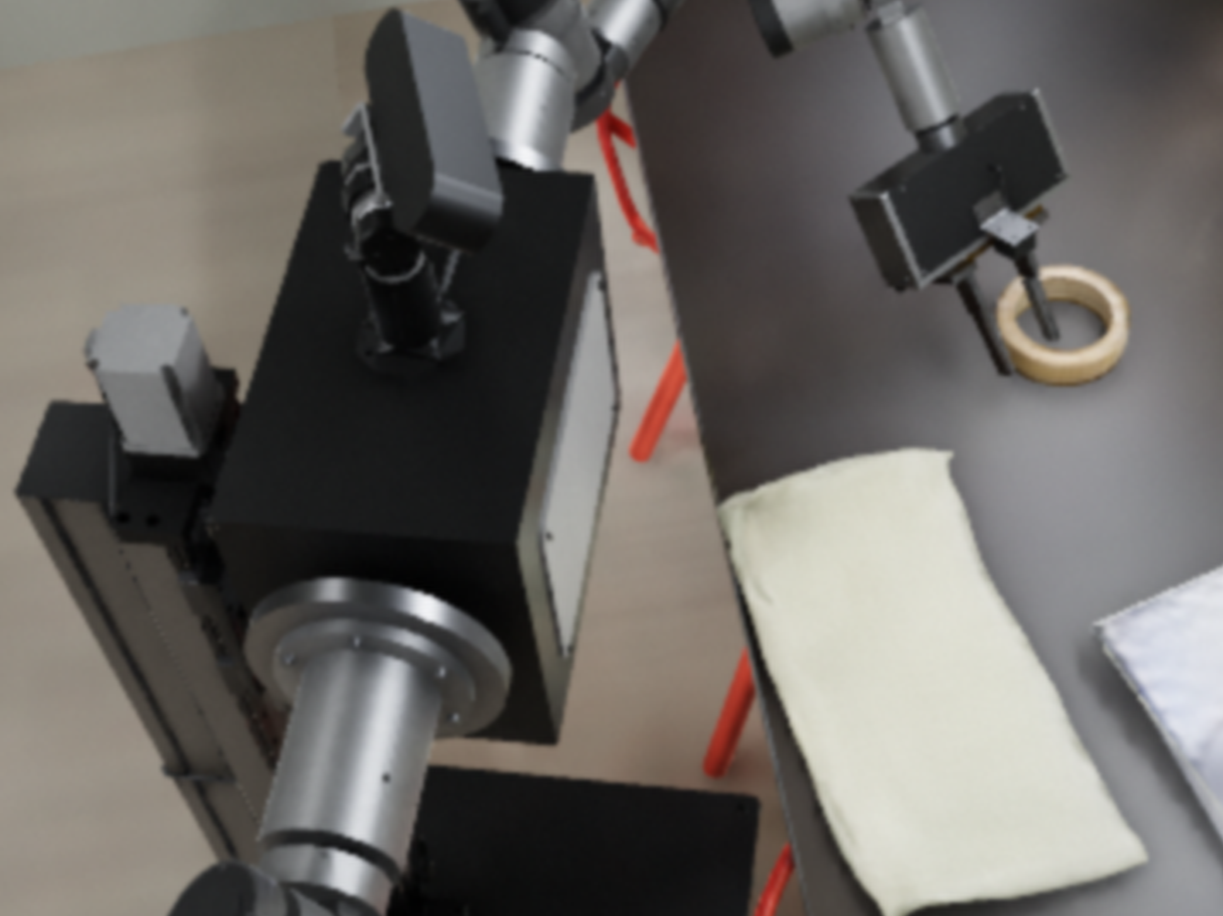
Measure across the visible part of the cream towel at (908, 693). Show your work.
Real size ~ 18.2 cm
Opposite edges: (799, 747), (1024, 637)
Size in pixels = sqrt((1024 - 799)**2 + (747 - 637)**2) = 250 px
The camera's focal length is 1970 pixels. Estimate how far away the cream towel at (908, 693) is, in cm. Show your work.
Depth = focal length * real size / size in pixels = 1970 * 18.2 / 250 = 143.4 cm
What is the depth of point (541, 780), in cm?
216.9
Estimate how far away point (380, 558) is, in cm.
112.0
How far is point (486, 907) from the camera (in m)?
2.09
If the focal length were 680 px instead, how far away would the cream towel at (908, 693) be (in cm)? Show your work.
Depth = focal length * real size / size in pixels = 680 * 18.2 / 250 = 49.5 cm
